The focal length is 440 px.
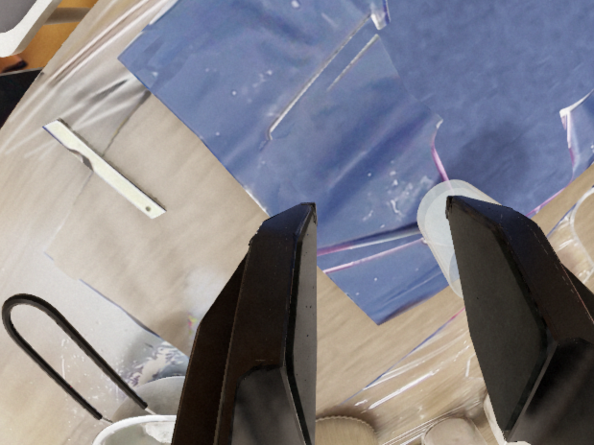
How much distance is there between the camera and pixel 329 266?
27.0 cm

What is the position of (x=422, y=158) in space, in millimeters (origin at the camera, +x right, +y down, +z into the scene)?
(71, -37, 244)

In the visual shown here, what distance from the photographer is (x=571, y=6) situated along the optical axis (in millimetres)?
207

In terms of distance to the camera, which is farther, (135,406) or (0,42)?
(0,42)

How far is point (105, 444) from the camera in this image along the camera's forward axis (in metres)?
0.26

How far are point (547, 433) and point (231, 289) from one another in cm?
5.6

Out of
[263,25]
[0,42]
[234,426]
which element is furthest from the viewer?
[0,42]

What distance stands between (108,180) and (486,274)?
21.5cm

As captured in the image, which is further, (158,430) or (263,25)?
(158,430)

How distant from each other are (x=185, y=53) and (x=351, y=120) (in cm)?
9.4

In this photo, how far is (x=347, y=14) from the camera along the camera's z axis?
0.21m

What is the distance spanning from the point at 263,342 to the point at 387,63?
19.9cm

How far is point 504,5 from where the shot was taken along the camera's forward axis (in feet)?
0.68

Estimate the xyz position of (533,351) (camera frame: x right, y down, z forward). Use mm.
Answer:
(31, 18, 52)

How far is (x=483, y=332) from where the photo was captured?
74 mm

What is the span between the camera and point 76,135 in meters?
0.22

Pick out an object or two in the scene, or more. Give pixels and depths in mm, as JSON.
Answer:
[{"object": "beige cup", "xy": [451, 439], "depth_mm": 333}, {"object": "blue mat", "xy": [402, 66], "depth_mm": 220}]

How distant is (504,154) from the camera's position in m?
0.25
